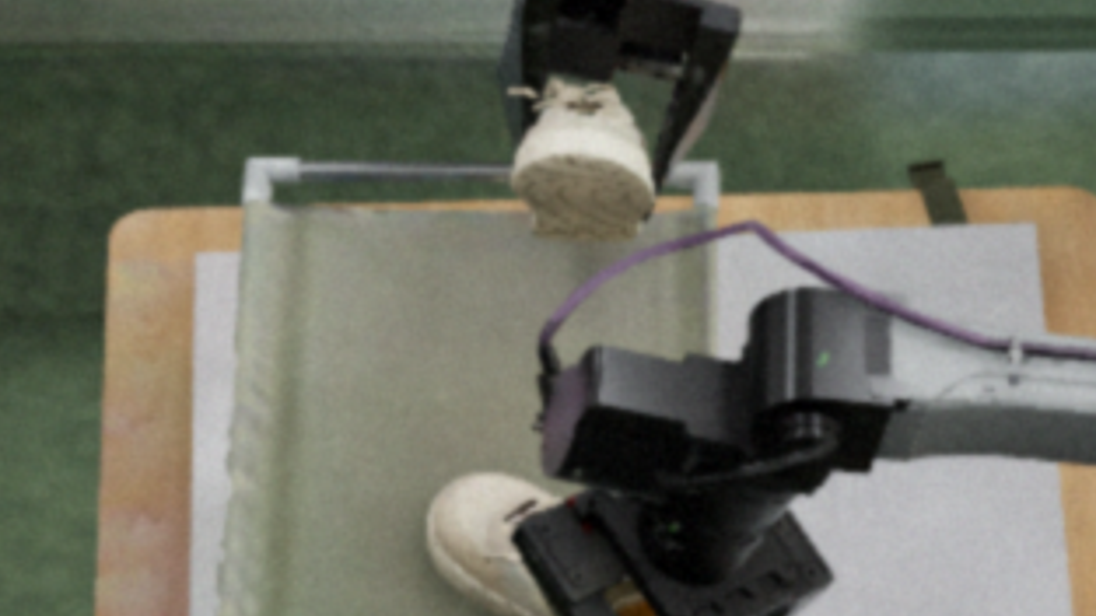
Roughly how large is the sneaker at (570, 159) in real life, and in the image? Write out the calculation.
Physical span ≈ 6.9 cm
Endpoints: (514, 159), (646, 159)
Span in pixels = 646 - 514 = 132 px
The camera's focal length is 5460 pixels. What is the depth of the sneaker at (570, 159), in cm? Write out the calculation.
Depth = focal length × physical span / span in pixels = 5460 × 6.9 / 132 = 285.4 cm
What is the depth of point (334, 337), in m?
3.02
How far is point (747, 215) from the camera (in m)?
3.31
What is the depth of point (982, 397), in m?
2.58
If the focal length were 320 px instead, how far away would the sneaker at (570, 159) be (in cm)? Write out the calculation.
Depth = focal length × physical span / span in pixels = 320 × 6.9 / 132 = 16.7 cm
